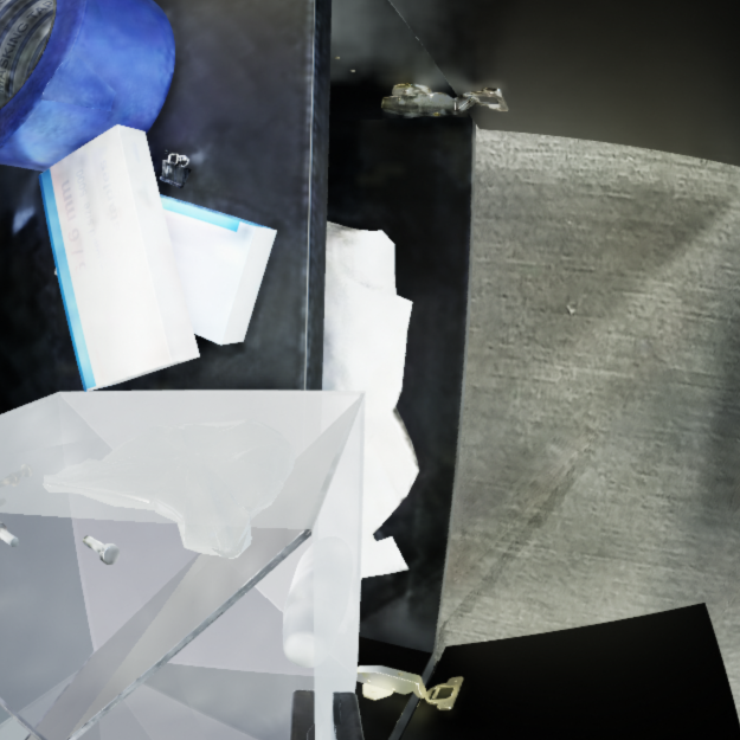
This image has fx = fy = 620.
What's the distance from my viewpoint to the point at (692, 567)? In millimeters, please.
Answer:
666 millimeters
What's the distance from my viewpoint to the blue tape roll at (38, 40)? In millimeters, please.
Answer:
277 millimeters
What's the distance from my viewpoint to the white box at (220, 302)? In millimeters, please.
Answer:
258 millimeters
